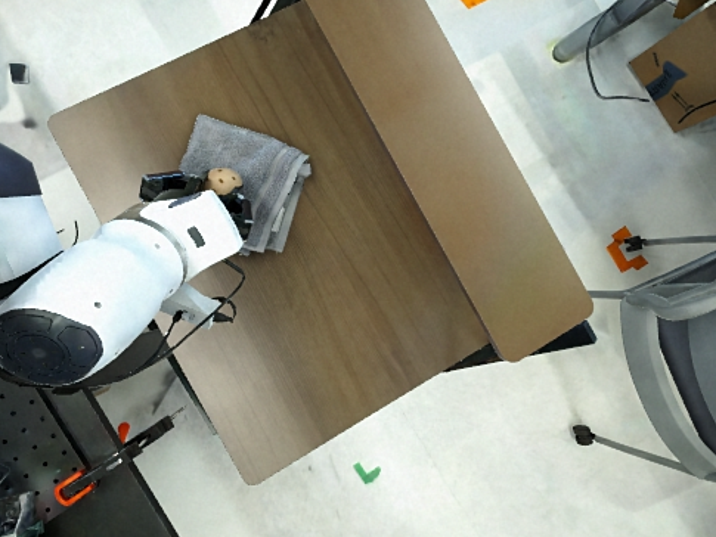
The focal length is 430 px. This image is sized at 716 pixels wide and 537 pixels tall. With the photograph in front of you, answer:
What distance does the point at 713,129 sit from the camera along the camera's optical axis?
1.550 m

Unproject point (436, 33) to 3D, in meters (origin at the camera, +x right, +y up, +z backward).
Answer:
(0.105, 0.317, -0.571)

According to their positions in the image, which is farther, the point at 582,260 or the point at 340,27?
the point at 582,260

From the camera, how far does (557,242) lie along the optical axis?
573mm

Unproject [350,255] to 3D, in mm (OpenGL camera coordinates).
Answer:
(-12, 20, -671)

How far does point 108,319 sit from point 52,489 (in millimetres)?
386

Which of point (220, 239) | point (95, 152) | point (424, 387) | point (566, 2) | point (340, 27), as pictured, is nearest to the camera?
point (220, 239)

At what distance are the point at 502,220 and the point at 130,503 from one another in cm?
60.9

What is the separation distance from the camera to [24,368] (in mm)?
303

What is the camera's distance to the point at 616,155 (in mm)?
1503

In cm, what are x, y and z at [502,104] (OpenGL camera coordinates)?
(49.8, 56.7, -146.5)

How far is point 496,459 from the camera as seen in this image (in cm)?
140.5

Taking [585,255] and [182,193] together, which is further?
[585,255]

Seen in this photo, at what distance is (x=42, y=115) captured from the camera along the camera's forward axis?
1.302m

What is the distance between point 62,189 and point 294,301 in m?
1.061

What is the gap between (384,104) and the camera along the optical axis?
0.557 metres

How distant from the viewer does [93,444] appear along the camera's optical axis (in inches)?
22.01

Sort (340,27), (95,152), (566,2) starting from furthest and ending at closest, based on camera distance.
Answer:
(566,2)
(95,152)
(340,27)

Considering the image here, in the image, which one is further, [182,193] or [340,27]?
[340,27]

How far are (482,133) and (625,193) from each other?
121.3 cm

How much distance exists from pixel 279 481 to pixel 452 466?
1.800ft

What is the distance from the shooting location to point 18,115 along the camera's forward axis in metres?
1.295

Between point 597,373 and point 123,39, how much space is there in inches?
74.45
